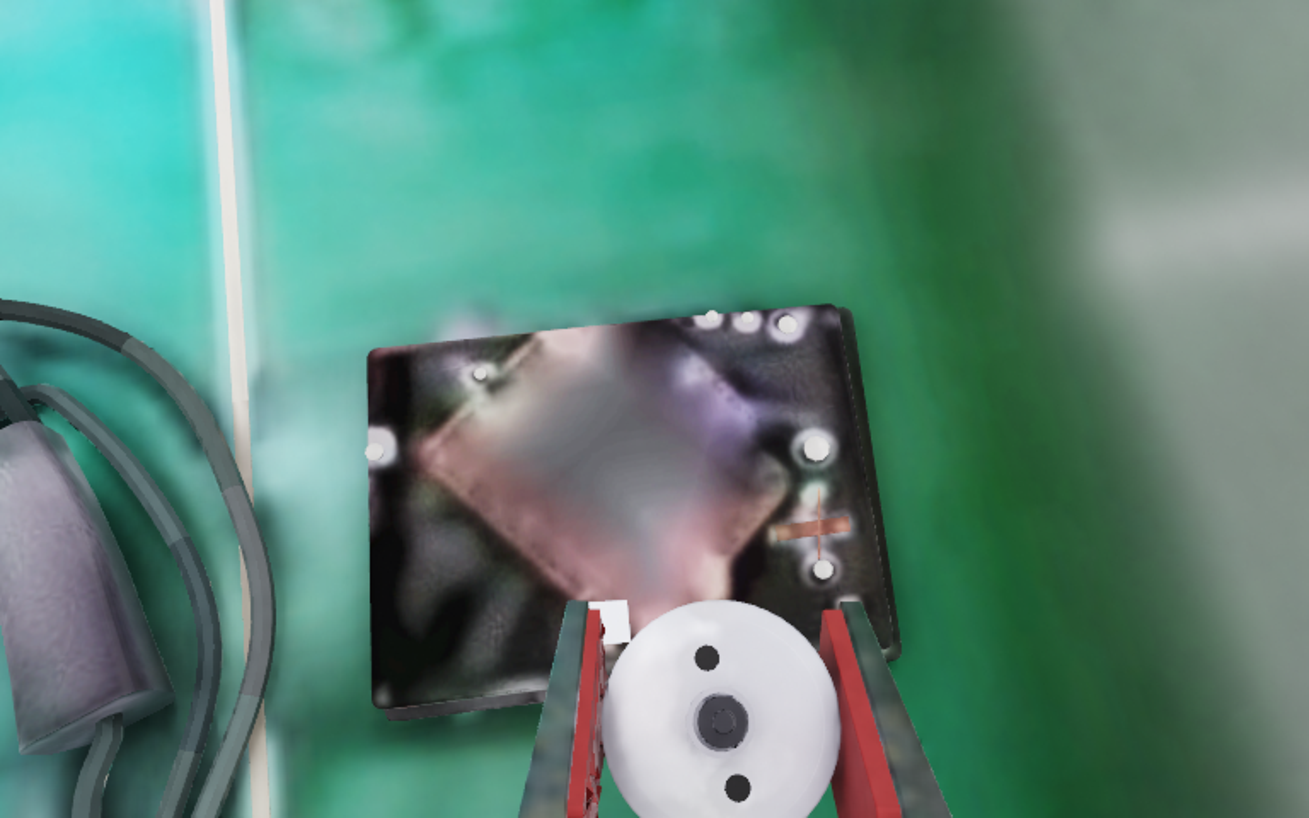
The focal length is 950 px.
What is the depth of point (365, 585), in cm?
26.5
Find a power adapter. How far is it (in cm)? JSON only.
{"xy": [94, 622], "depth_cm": 23.3}
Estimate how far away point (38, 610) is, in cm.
23.5
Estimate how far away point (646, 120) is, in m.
0.308
